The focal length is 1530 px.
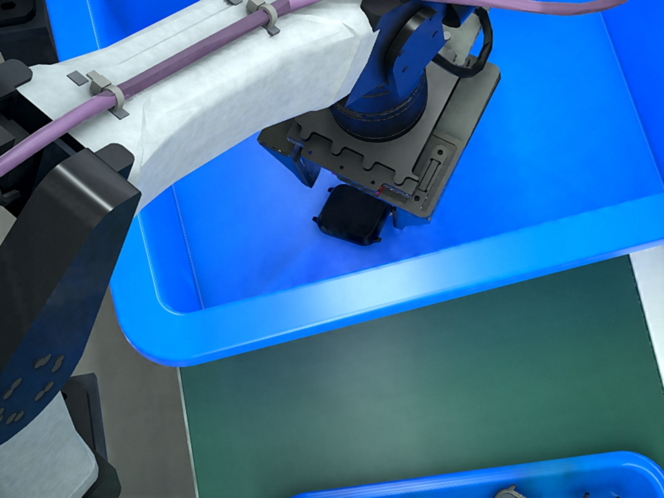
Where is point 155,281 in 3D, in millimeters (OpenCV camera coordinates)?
(-98, 18, 858)

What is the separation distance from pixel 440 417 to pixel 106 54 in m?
0.44

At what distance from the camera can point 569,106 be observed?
1.02 meters

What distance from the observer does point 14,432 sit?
23.54 inches

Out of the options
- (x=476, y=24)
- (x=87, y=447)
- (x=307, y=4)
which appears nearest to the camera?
(x=307, y=4)

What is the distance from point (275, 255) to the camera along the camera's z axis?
991 mm

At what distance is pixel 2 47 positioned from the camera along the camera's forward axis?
1.24 metres

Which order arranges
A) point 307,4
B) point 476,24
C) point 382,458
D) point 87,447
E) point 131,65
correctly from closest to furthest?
point 131,65 → point 307,4 → point 87,447 → point 476,24 → point 382,458

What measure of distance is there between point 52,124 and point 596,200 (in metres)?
0.54

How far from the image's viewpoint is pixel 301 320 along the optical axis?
0.85m

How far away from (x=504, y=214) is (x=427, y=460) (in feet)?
0.56

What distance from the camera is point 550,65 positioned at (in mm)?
1034

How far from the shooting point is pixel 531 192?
1003 mm

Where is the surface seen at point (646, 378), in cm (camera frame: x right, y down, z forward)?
(19.8, 8.1, 96.5)

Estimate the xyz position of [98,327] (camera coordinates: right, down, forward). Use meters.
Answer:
(-0.267, 0.090, 1.759)

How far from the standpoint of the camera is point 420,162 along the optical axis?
34.69 inches

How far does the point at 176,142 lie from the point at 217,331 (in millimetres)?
273

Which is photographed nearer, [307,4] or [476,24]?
[307,4]

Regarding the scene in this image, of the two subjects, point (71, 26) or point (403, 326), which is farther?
point (403, 326)

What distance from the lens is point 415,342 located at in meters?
0.97

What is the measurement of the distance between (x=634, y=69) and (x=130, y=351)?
88.4 centimetres

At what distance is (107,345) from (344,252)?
2.663 ft

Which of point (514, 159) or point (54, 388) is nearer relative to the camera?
point (54, 388)
